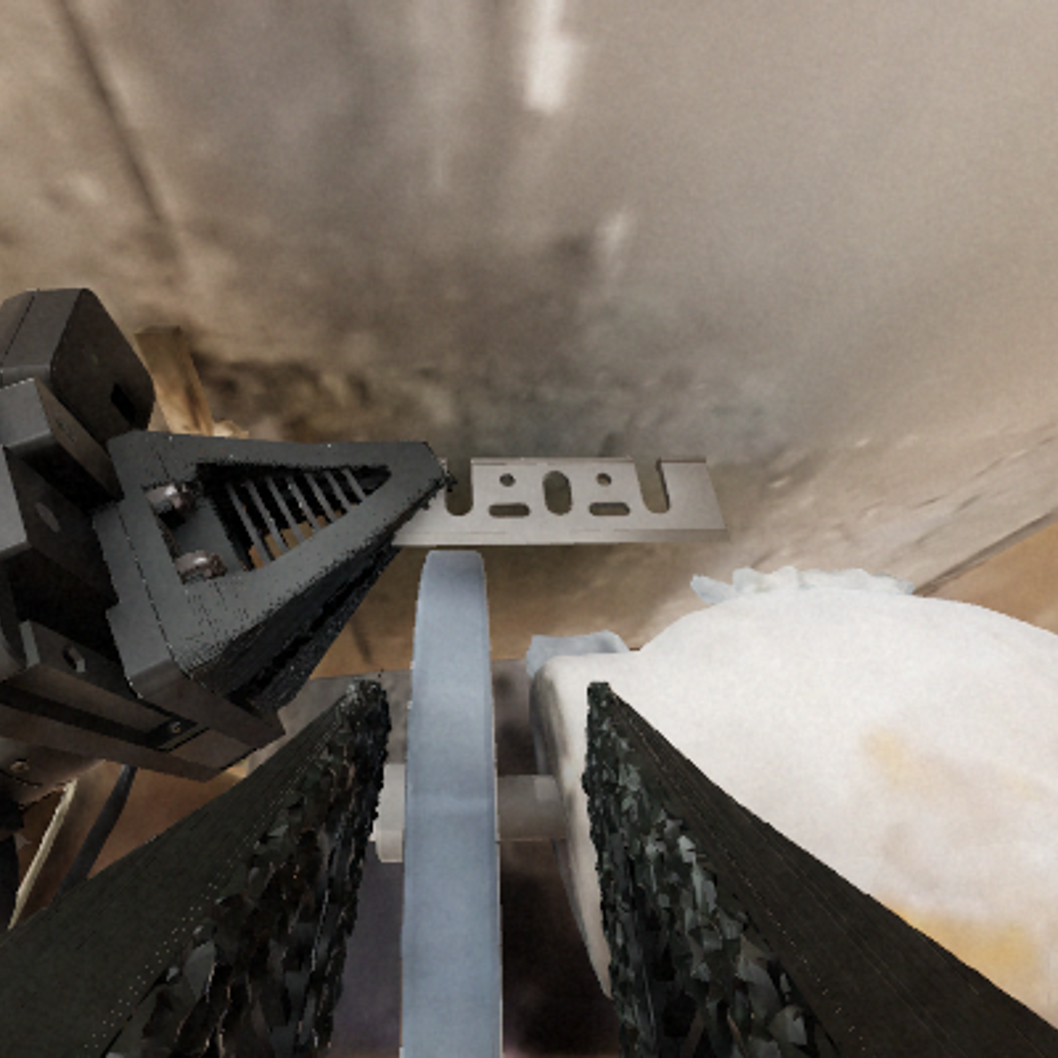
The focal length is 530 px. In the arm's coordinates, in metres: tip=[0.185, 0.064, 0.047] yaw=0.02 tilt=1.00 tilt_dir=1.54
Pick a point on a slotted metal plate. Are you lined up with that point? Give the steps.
Slotted metal plate: pixel (694, 488)
Spot straight below the gripper: (457, 789)
Offset right in the picture ≈ 0.061 m
Offset up in the picture ≈ 0.070 m
Picture right, in the arm's axes = (cos(yaw), sin(yaw)) = (cos(0.02), sin(0.02)) = (1.000, 0.020)
Picture up, in the arm's axes = (-sin(yaw), cos(yaw)) = (-0.020, 1.000)
Move = offset right · picture right + offset up · picture up = 0.061 · (1.000, 0.020) + 0.070 · (-0.020, 1.000) = (0.060, 0.071) m
Goal = tip + move = (0.185, 0.064) + (0.060, 0.071) = (0.245, 0.135) m
Length of the move = √(0.060² + 0.071²) = 0.093 m
Lined up (within 0.02 m)? 0.093 ≥ 0.02, so no
